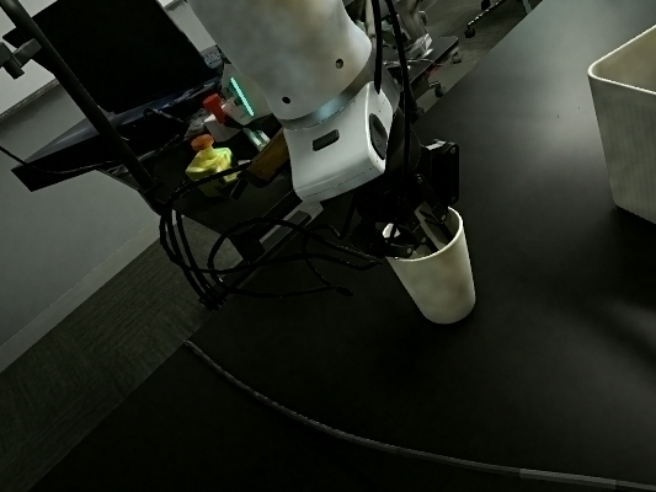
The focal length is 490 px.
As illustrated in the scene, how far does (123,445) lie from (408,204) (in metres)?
0.45

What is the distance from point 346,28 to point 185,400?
47.6cm

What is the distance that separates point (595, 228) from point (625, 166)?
78 millimetres

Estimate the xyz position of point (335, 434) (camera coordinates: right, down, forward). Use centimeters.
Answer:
(0.7, 17.6, 45.7)

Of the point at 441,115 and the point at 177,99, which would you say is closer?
the point at 441,115

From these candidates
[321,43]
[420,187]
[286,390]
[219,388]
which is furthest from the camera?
[219,388]

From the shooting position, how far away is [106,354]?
2.06 meters

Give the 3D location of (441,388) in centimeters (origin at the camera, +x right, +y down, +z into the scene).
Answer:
(10.8, 13.6, 47.4)

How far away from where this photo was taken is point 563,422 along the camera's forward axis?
1.338ft

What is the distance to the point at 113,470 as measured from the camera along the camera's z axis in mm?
566

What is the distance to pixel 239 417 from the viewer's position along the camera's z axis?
1.797 feet

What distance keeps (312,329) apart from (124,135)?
0.92 meters

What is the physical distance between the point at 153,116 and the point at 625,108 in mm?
1054

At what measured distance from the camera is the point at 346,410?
19.63 inches

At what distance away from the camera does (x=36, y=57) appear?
1.17 m

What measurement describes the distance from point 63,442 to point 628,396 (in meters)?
1.92

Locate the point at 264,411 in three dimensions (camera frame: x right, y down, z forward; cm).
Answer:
(-7.1, 18.4, 54.0)

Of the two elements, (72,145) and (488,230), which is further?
(72,145)

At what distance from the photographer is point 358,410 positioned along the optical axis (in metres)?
0.49

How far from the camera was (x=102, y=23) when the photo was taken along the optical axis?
41.86 inches

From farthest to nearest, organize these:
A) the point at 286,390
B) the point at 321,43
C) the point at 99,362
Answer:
the point at 99,362
the point at 286,390
the point at 321,43

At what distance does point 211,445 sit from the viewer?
535 mm

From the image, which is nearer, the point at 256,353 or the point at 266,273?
the point at 256,353
